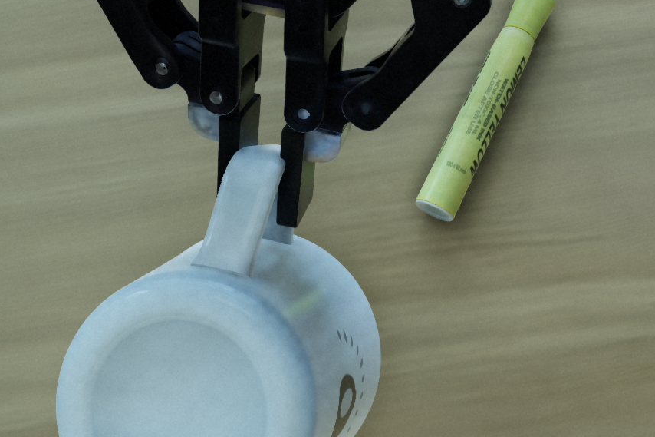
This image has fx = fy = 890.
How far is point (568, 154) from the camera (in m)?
0.40
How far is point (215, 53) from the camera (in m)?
0.27
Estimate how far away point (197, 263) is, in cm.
26.5
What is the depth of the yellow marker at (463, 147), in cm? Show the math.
Actual size ≈ 9.4 cm
Edges: (431, 215), (521, 29)
Size in pixels = √((521 − 431)² + (215 − 29)²) = 207 px
Depth = focal length × actual size / size in pixels = 890 × 9.4 / 207 = 40.4 cm
